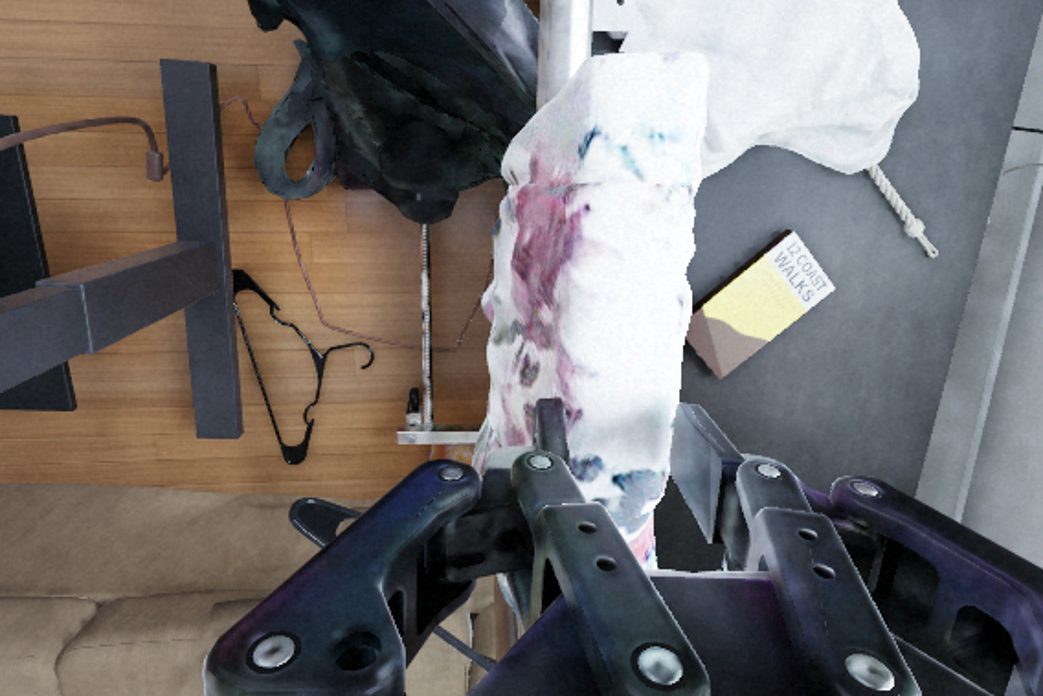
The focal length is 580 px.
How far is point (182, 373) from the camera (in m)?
1.114
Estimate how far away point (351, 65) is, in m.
0.848
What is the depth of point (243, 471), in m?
1.180
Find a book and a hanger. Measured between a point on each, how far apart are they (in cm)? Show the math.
Book: at (757, 292), depth: about 67.8 cm
Hanger: at (243, 278), depth: about 107.4 cm
Offset across the image: about 81.0 cm
Depth offset = 107.4 - 67.8 = 39.6 cm
Distance = sqrt(offset across the image^2 + depth offset^2) = sqrt(81.0^2 + 39.6^2) = 90.2 cm
